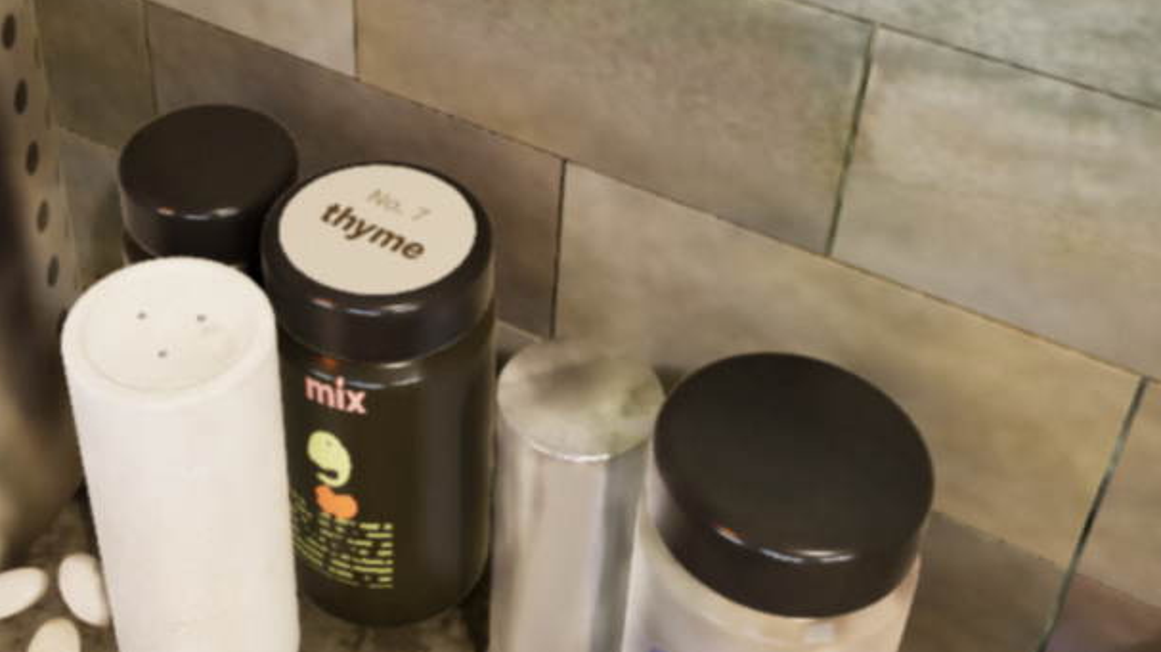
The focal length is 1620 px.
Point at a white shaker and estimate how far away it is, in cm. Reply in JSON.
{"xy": [188, 576], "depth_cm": 29.1}
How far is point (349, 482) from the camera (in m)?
0.307
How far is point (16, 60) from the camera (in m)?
0.305
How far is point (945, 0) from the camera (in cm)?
24.4
